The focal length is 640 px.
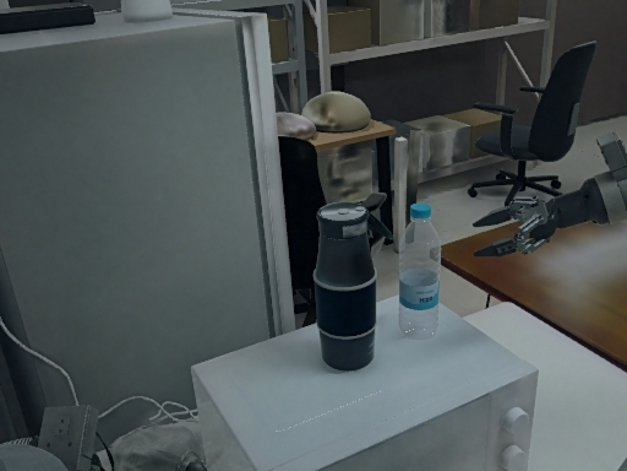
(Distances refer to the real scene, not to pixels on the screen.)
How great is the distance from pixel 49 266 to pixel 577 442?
3.306 ft

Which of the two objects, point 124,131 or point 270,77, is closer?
point 124,131

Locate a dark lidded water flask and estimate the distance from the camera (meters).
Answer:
(348,303), 0.934 meters

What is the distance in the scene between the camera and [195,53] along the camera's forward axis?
1.16 meters

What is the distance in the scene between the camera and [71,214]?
111.0cm

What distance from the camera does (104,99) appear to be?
1.09 metres

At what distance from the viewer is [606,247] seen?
194.6cm

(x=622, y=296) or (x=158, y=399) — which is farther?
(x=622, y=296)

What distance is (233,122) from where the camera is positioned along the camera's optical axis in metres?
1.25

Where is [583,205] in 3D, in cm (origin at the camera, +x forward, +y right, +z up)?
(91.5, 38.5, 4.3)

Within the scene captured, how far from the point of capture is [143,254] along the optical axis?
121.6cm

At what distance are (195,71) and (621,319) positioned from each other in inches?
46.55

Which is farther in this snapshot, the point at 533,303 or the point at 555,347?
the point at 533,303

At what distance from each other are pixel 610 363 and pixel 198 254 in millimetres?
916

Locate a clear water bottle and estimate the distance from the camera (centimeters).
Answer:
(413, 320), 103.9 centimeters

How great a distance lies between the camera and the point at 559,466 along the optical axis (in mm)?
1142

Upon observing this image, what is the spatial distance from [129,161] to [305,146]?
1.14m

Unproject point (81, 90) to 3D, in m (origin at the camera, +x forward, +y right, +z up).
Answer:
(1.059, -0.383, 0.240)

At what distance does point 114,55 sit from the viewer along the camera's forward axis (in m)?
1.07
